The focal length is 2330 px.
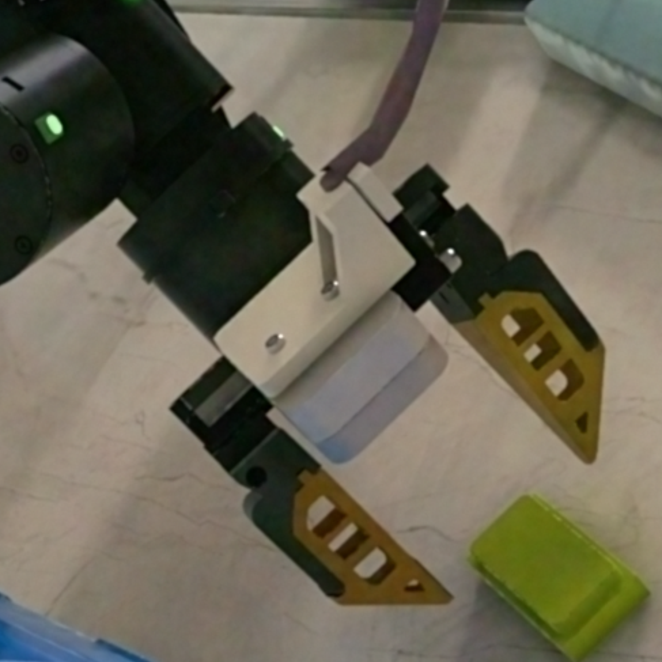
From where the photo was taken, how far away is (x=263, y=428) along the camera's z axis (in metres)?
0.677

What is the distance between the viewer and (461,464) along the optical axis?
2.628 ft

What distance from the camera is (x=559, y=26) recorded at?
0.907m

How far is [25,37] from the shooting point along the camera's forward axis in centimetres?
62.6

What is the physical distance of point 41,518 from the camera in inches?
36.81

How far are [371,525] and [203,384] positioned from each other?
6.4 cm

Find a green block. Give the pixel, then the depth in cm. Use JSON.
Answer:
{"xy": [558, 600], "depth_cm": 70.4}

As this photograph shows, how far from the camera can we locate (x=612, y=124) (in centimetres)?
88.9

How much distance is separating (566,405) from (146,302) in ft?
1.176

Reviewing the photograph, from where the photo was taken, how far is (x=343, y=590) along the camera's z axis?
0.669m

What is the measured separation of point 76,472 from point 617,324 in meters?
0.253

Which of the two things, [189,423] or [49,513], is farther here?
[49,513]

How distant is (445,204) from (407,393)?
10.2 cm

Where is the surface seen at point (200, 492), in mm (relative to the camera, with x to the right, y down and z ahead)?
(-50, 61, 882)

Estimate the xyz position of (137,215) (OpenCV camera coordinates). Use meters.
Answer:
(-0.056, -0.034, 0.681)

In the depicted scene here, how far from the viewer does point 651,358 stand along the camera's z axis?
30.72 inches
